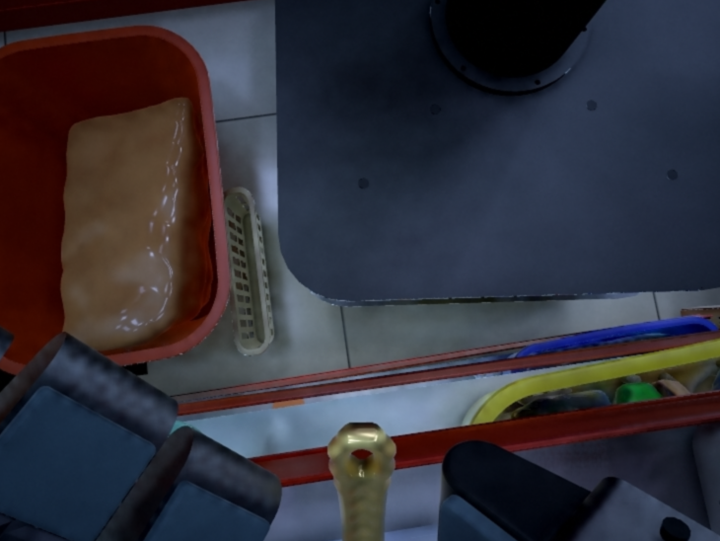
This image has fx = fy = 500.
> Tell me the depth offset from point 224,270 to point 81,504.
about -65.9 cm
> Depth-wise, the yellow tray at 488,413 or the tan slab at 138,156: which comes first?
the yellow tray
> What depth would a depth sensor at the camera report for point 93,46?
about 78.9 cm
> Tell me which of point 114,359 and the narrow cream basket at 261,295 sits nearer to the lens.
point 114,359
